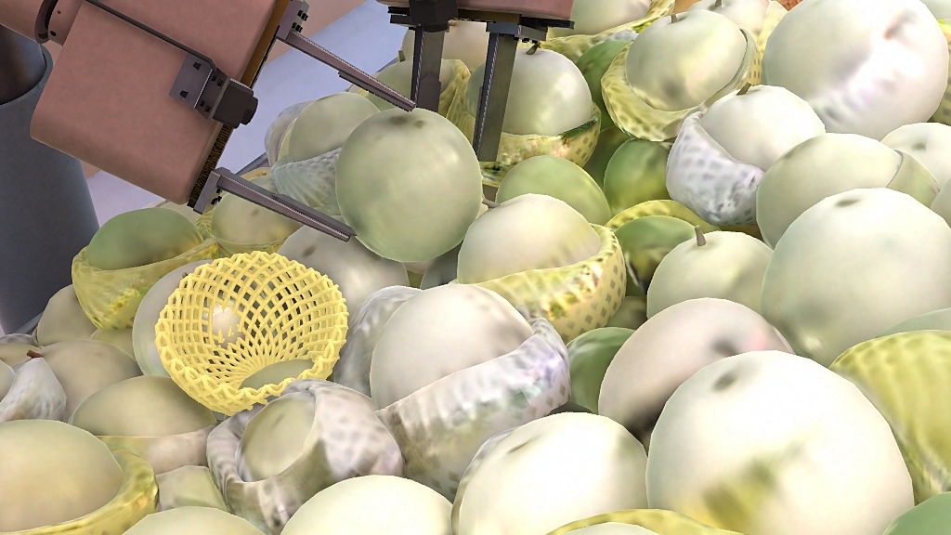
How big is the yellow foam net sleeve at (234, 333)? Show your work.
Actual size ≈ 11.2 cm
Edges: (162, 364), (338, 290)
Size in the image = √((338 - 162)² + (364 - 290)²) = 191 px
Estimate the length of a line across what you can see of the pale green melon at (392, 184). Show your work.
Actual size ≈ 9.4 cm
Edges: (335, 184), (482, 184)
Size in the image = 482 - 335 = 147 px
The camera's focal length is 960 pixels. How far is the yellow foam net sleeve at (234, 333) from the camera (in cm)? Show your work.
Depth = focal length × actual size / size in the image = 960 × 11.2 / 191 = 56.3 cm
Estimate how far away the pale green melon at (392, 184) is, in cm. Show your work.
Depth = focal length × actual size / size in the image = 960 × 9.4 / 147 = 61.4 cm
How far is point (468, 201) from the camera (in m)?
0.61
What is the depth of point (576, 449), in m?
0.39
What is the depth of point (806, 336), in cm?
44.1
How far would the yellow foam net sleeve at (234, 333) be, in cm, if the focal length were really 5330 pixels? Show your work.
Depth = focal length × actual size / size in the image = 5330 × 11.2 / 191 = 312.5 cm
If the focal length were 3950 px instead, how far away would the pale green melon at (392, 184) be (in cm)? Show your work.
Depth = focal length × actual size / size in the image = 3950 × 9.4 / 147 = 252.6 cm
